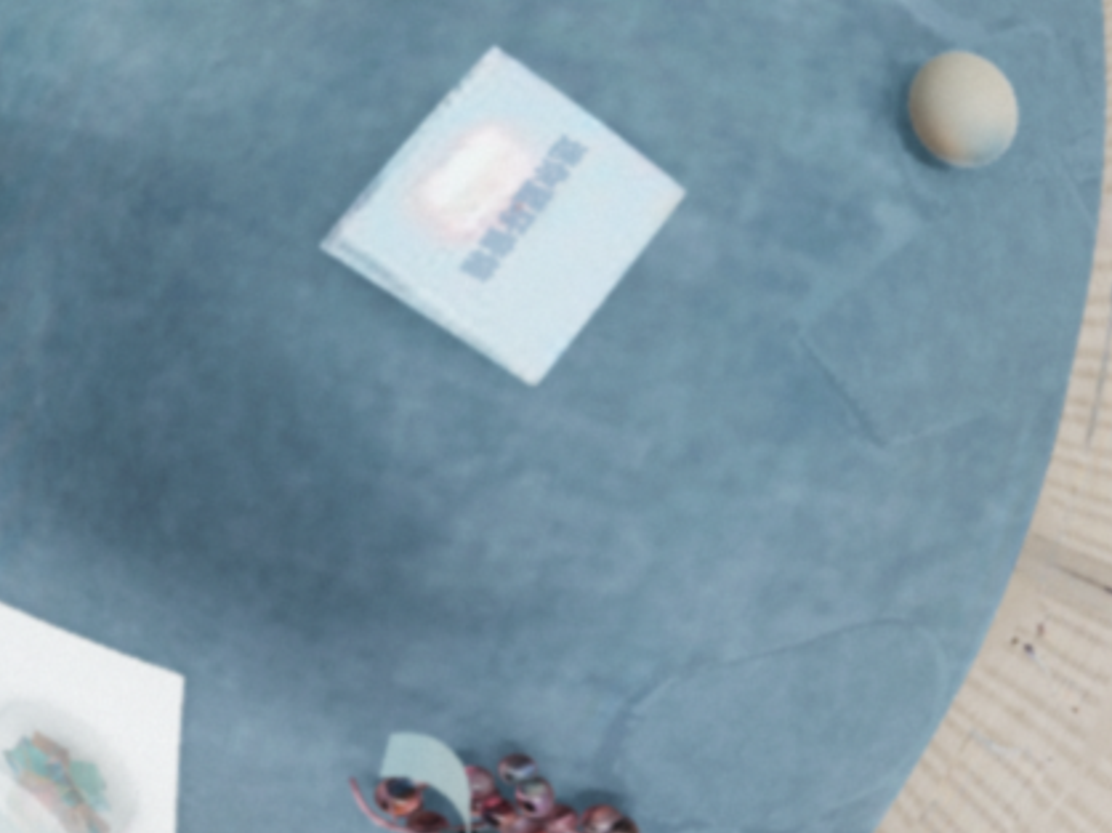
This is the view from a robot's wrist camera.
Would a 9 centimetres slot accommodate the light blue box widthwise?
A) No
B) Yes
Answer: B) Yes
Which is farther from the spot the photo was taken from, the light blue box or the clear plastic jar at (62,746)?
A) the clear plastic jar
B) the light blue box
Answer: A) the clear plastic jar
